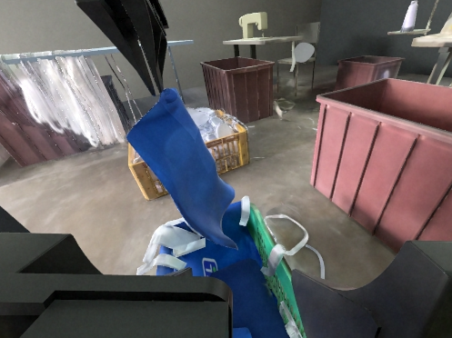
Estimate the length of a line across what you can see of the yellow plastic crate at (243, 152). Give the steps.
Actual size ≈ 25.5 cm
Opposite edges: (212, 152), (248, 137)
Size in the image = √((248 − 212)² + (152 − 137)²) = 39 px
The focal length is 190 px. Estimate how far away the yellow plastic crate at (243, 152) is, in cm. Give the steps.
Depth = focal length × actual size / size in the image = 190 × 25.5 / 39 = 124.2 cm
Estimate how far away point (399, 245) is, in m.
0.754
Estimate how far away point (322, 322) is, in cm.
9.0
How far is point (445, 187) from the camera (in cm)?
56.6
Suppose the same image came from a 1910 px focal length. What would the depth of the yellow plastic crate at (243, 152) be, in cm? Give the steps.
Depth = focal length × actual size / size in the image = 1910 × 25.5 / 39 = 1248.8 cm
